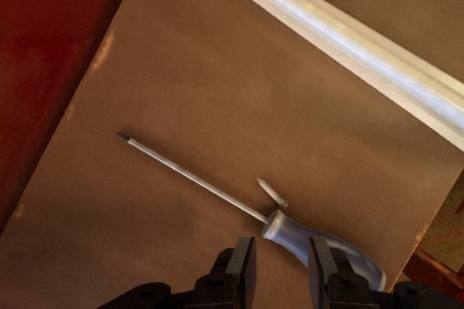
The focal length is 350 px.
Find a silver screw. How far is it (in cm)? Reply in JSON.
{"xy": [283, 205], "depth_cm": 21.6}
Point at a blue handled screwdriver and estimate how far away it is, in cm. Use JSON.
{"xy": [274, 225], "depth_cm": 20.4}
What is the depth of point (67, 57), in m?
0.22
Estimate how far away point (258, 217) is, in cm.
21.1
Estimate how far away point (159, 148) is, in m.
0.21
